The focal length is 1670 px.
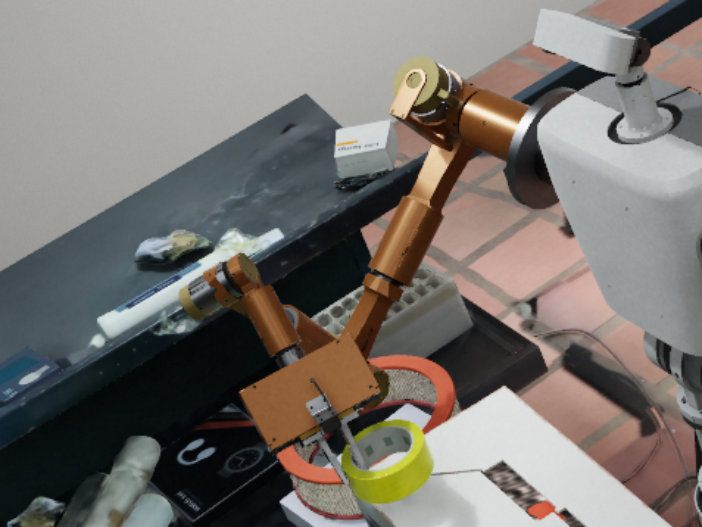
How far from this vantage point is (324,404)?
2055 millimetres

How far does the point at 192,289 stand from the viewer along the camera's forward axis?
82.76 inches

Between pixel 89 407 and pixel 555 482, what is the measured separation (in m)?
1.18

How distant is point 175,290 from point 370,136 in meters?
0.42

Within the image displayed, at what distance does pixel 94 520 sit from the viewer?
9.220ft

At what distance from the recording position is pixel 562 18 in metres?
1.91

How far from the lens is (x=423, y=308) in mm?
2939

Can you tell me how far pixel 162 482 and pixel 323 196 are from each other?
2.030ft

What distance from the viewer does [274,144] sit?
9.471ft

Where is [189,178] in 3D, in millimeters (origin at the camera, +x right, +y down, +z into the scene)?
(-279, -146, 2893)

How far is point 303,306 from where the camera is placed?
124.61 inches

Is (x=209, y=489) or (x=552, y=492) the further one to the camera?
(x=209, y=489)

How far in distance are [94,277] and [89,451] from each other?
0.47 m

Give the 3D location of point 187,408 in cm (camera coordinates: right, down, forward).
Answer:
(-30.4, 27.0, 311.8)

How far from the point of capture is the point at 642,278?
201.8 cm

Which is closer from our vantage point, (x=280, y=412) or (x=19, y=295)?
(x=280, y=412)

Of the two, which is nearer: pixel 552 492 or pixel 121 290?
pixel 552 492
